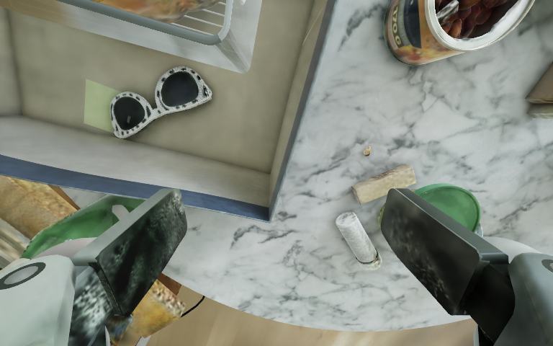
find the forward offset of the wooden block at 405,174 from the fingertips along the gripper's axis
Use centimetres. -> 14.1 centimetres
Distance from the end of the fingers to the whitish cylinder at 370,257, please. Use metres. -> 0.237 metres
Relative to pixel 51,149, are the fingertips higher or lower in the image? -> lower
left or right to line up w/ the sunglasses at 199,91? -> left
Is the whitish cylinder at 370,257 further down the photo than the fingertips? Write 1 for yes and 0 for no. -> 1
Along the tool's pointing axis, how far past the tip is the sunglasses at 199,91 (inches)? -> 5.6 inches
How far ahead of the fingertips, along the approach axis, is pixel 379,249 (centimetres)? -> 15.2 centimetres
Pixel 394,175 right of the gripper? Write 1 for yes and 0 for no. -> 1
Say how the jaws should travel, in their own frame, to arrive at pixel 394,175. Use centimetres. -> right: 14.8 centimetres / down: 4.5 centimetres / forward: 14.1 centimetres
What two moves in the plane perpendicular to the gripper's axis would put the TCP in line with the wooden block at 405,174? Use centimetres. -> right: 16.0 centimetres / down: 4.3 centimetres
